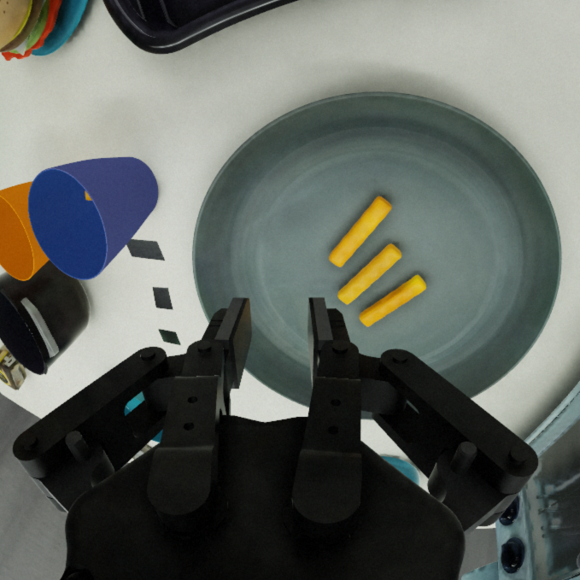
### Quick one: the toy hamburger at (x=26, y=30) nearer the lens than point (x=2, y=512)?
Yes.

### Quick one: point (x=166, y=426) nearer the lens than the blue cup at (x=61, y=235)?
Yes.

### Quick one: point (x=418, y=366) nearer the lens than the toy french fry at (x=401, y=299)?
Yes.

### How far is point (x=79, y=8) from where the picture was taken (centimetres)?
15.5cm.

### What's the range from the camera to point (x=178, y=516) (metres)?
0.046m.

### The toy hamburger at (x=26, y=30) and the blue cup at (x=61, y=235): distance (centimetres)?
16.7cm.

